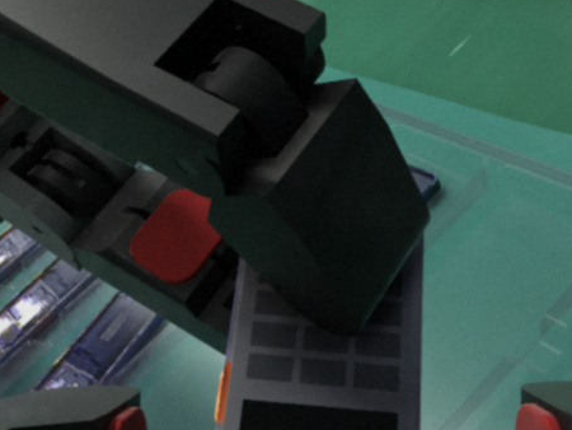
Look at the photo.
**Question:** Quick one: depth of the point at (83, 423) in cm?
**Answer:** 13.9

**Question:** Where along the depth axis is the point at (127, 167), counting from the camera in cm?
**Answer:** 30.7

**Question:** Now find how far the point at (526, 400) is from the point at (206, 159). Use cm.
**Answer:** 8.7

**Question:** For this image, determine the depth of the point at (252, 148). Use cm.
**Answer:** 17.5

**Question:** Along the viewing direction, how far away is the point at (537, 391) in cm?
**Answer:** 16.6

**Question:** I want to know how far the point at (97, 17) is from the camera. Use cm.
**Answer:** 16.8

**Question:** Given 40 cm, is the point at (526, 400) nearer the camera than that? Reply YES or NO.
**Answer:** YES

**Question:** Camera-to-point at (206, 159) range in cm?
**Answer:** 16.0

